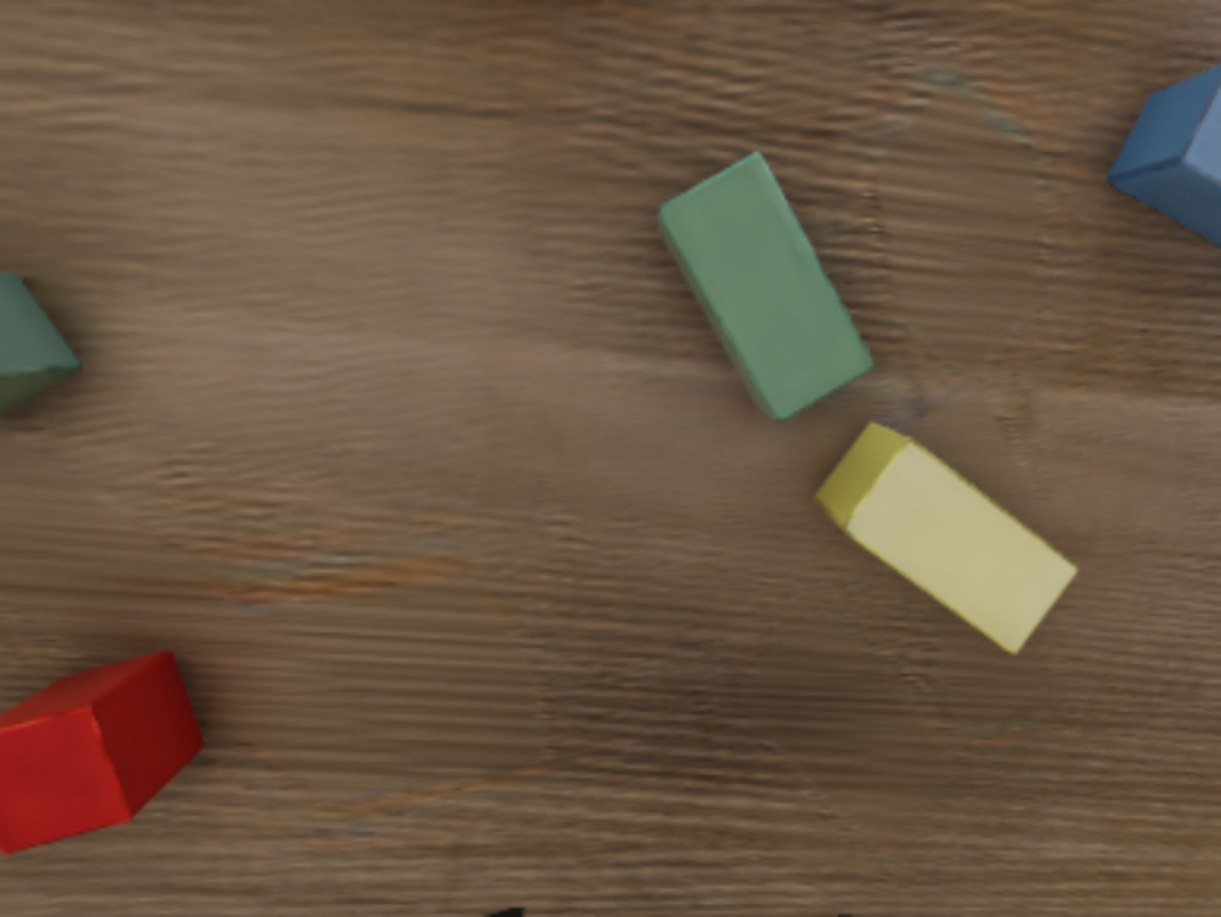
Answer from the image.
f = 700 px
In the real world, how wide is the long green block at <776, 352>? Somewhere near 32 millimetres.
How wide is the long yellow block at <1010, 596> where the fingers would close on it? Roughly 29 millimetres.
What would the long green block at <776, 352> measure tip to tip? My estimate is 60 millimetres.
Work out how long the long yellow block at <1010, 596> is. Somewhere around 65 millimetres.
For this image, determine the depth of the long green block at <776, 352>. The camera is 172 millimetres from the long green block at <776, 352>.
